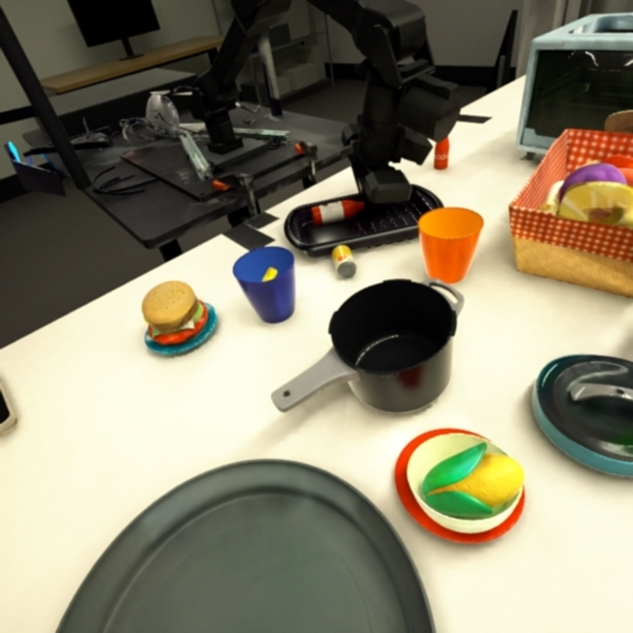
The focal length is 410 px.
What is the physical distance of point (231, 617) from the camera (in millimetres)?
293

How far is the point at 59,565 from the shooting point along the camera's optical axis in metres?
0.345

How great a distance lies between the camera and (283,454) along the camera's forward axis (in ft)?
1.287

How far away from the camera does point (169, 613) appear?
0.300m

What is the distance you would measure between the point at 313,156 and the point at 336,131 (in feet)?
0.719

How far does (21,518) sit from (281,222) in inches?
21.94

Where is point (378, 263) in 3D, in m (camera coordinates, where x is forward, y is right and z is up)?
(0.605, 0.092, 0.079)

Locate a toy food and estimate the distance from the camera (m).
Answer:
[457,480], 0.294 m

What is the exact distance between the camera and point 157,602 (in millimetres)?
307

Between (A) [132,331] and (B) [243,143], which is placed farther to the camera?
(B) [243,143]

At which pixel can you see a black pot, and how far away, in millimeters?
[413,353], 447 millimeters

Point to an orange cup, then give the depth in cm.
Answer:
(452, 246), 49.0 cm

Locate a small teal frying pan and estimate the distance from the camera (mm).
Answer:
(609, 467), 320 mm

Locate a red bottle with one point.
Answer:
[332,213]

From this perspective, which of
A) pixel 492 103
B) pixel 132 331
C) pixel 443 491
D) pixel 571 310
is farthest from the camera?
pixel 492 103

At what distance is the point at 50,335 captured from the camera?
596 millimetres

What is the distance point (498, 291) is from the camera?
1.704ft

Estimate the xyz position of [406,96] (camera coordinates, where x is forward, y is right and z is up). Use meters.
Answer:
(0.519, 0.114, 0.280)

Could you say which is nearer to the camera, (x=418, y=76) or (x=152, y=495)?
(x=152, y=495)

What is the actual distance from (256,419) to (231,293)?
9.30 inches

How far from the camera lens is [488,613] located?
0.278m

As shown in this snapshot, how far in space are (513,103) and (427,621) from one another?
3.804ft

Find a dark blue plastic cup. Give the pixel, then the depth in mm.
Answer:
[281,302], 506 mm
